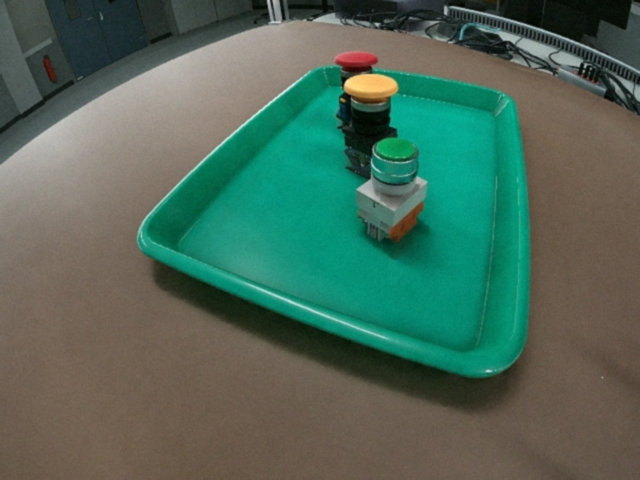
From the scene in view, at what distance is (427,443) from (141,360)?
0.169m

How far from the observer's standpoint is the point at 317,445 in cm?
13.5

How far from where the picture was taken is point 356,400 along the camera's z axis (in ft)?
0.488

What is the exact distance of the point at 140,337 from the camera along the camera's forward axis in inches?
7.11

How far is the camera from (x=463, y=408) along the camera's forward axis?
0.138 m

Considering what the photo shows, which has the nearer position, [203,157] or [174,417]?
[174,417]

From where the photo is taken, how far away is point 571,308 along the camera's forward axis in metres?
0.163

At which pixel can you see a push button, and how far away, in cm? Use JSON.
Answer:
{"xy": [396, 182], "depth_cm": 17.7}

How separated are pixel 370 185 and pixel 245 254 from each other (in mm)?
94

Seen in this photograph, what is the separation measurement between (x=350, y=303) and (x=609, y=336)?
0.177 metres

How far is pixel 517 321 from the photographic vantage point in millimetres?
136

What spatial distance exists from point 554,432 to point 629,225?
0.212 metres

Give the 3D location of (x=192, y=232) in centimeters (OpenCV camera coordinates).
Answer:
(-9.7, -0.6, 23.4)

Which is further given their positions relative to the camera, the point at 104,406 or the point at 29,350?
the point at 29,350

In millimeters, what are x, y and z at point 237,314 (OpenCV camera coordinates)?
(-50, 45, 188)

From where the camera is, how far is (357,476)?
0.123 metres

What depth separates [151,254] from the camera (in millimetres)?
190

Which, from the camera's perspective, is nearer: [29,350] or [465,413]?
[465,413]
